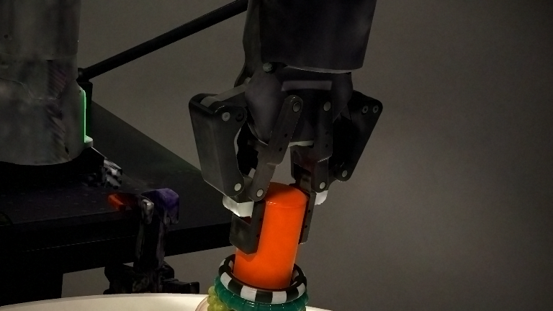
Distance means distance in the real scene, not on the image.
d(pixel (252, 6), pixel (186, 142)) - 5.6 ft.
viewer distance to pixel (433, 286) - 6.9 ft.
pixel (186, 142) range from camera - 7.0 ft.
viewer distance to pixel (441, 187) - 6.6 ft.
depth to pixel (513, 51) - 6.2 ft.
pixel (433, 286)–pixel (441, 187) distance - 1.0 ft.
